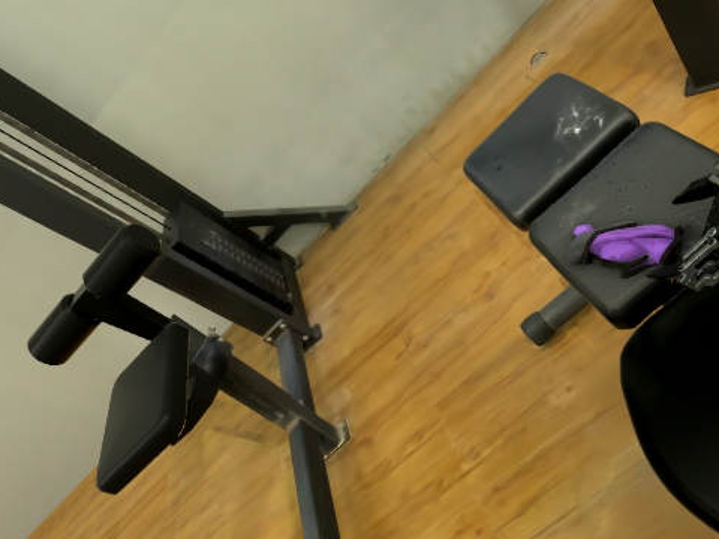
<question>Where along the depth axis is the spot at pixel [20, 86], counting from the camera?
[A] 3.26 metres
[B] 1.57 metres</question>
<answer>[B] 1.57 metres</answer>
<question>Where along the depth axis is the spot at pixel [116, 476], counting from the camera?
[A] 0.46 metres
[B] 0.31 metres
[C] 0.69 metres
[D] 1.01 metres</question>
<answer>[D] 1.01 metres</answer>
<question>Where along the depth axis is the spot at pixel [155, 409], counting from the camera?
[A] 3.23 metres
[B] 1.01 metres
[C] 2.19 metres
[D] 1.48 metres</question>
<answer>[B] 1.01 metres</answer>
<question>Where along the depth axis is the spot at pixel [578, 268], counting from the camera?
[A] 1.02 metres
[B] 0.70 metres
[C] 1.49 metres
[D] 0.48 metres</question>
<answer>[B] 0.70 metres</answer>
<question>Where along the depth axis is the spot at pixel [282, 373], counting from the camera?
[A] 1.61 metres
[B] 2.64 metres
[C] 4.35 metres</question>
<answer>[A] 1.61 metres</answer>
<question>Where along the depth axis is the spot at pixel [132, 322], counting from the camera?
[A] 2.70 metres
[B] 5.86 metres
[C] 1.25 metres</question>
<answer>[C] 1.25 metres</answer>
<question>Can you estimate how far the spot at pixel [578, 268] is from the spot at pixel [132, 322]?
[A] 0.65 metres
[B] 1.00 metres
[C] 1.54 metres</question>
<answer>[B] 1.00 metres</answer>
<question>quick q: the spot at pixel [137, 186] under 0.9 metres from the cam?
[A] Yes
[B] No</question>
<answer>[B] No</answer>
